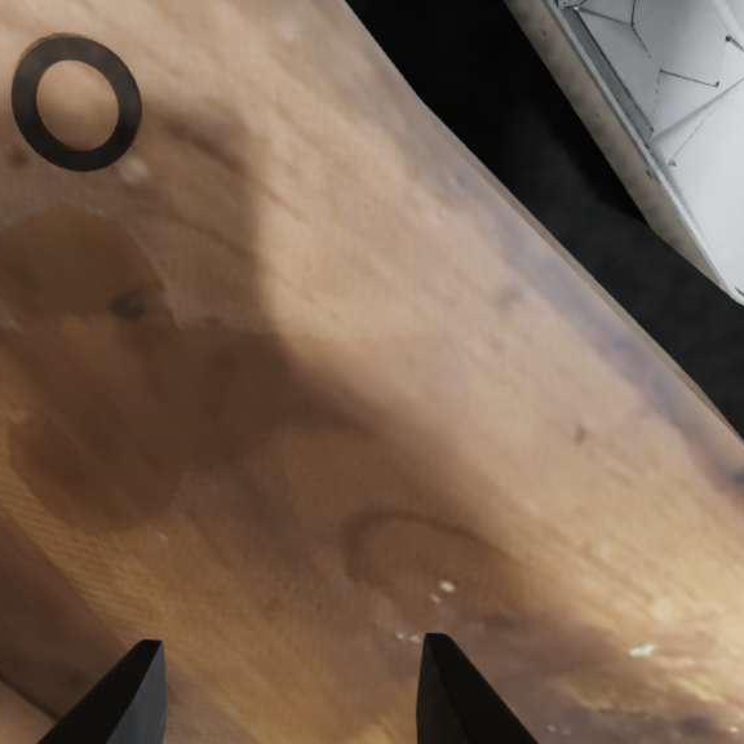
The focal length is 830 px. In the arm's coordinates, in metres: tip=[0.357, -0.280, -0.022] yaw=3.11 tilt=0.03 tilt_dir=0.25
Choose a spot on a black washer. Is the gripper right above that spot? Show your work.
Black washer: pixel (66, 154)
Where the gripper would land: (311, 475)
Offset right in the picture ≈ -0.040 m
Offset up in the picture ≈ 0.058 m
Picture right, in the arm's axes = (cos(yaw), sin(yaw)) = (cos(3.11), sin(3.11)) = (-1.000, 0.032)
Picture up, in the arm's axes = (-sin(yaw), cos(yaw)) = (-0.032, -1.000)
Move = offset right · picture right + offset up · picture up = -0.040 · (-1.000, 0.032) + 0.058 · (-0.032, -1.000) = (0.038, -0.059) m
Target = tip + move = (0.357, -0.280) + (0.038, -0.059) = (0.395, -0.339) m
Distance to move = √(0.038² + (-0.059)²) = 0.070 m
Lined up (within 0.02 m)? 0.070 ≥ 0.02, so no
